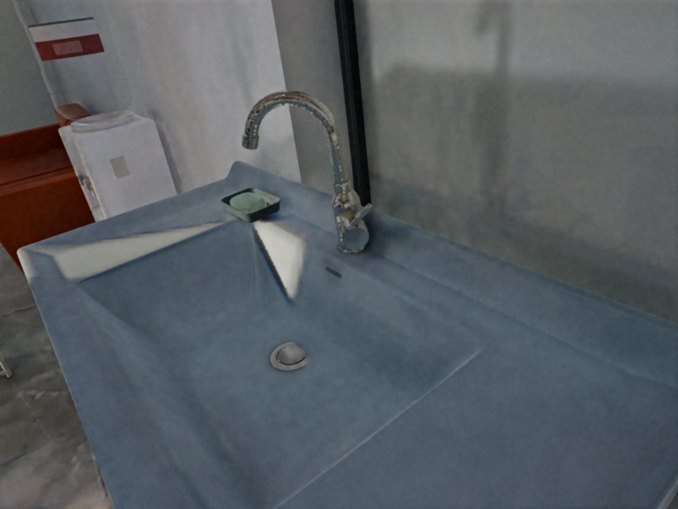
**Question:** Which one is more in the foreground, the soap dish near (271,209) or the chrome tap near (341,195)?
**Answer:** chrome tap

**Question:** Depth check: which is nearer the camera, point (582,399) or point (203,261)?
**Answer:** point (582,399)

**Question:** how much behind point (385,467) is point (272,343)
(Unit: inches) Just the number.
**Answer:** 15.4

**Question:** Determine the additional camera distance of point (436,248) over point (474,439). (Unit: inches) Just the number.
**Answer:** 9.6

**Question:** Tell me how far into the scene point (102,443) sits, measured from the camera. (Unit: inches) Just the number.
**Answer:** 18.5

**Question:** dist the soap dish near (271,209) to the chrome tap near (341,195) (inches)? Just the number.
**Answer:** 9.9

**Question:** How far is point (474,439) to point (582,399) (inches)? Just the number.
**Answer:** 4.7

